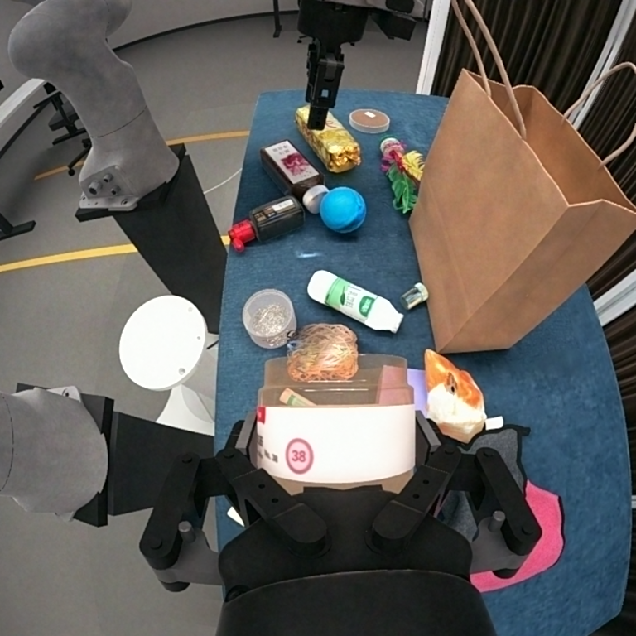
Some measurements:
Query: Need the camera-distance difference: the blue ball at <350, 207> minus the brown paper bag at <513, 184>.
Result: The blue ball at <350, 207> is farther by 20.8 cm.
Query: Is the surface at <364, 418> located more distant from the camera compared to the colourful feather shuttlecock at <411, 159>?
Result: no
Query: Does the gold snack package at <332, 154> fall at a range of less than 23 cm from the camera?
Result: no
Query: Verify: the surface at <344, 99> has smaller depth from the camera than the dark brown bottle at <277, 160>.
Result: no
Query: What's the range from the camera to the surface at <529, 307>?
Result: About 27.5 cm from the camera.
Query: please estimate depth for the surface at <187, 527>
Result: Looks like 8.4 cm.
